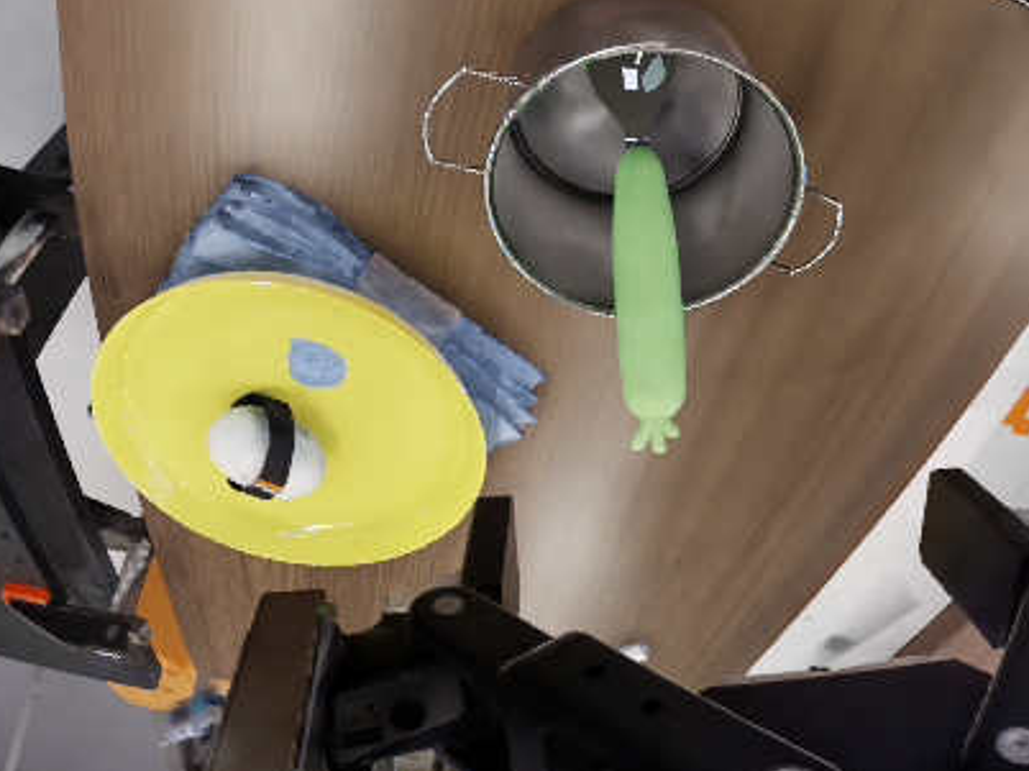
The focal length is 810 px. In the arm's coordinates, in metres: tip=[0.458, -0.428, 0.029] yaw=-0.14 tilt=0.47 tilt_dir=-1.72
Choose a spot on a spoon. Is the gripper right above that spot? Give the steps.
Spoon: at (641, 303)
Where the gripper would land: (659, 220)
Gap right in the picture ≈ -0.008 m
Gap up in the picture ≈ -0.017 m
Picture right, in the arm's axes = (cos(yaw), sin(yaw)) = (cos(-0.14), sin(-0.14)) = (0.990, -0.140)
Picture up, in the arm's axes = (-sin(yaw), cos(yaw)) = (0.140, 0.990)
Move = gap right × picture right + gap up × picture up = -0.008 × (0.990, -0.140) + (-0.017) × (0.140, 0.990) = (-0.010, -0.016) m
New position = tip + move = (0.458, -0.428) + (-0.010, -0.016) = (0.448, -0.444) m
Distance to move = √((-0.010)² + (-0.016)²) = 0.019 m
Lined up (within 0.02 m)? 0.019 < 0.02, so yes
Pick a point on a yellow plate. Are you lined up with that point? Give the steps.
Yellow plate: at (392, 439)
Where the gripper would land: (659, 220)
Gap right in the picture ≈ -0.112 m
Gap up in the picture ≈ -0.131 m
Picture right, in the arm's axes = (cos(yaw), sin(yaw)) = (cos(-0.14), sin(-0.14)) = (0.990, -0.140)
Picture up, in the arm's axes = (-sin(yaw), cos(yaw)) = (0.140, 0.990)
Move = gap right × picture right + gap up × picture up = -0.112 × (0.990, -0.140) + (-0.131) × (0.140, 0.990) = (-0.129, -0.114) m
New position = tip + move = (0.458, -0.428) + (-0.129, -0.114) = (0.329, -0.542) m
Distance to move = √((-0.129)² + (-0.114)²) = 0.172 m
Lined up (within 0.02 m)? 0.172 ≥ 0.02, so no
